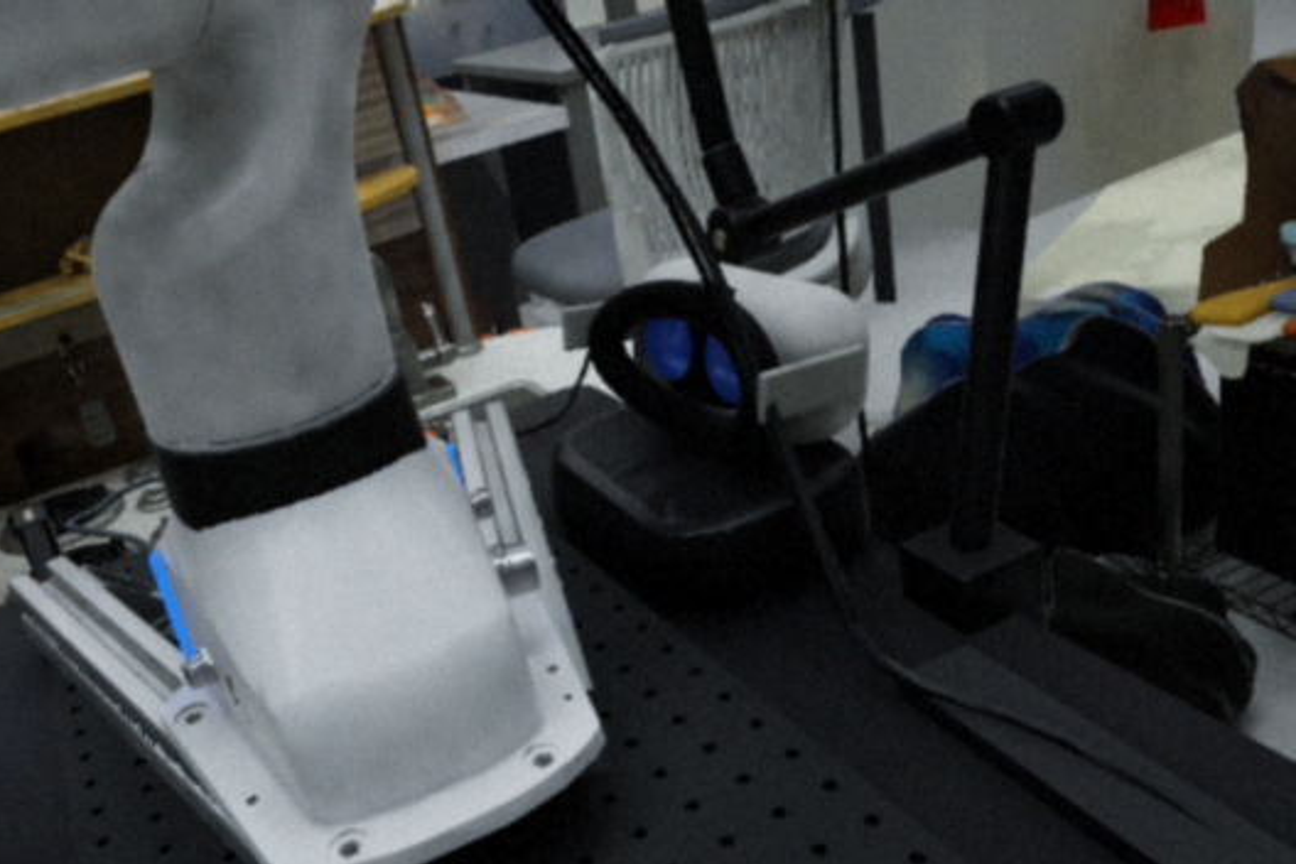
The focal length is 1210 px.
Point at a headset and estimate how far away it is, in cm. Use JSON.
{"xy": [801, 349], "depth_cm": 63.8}
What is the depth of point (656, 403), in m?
0.73
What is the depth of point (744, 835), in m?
0.48
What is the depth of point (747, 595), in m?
0.63
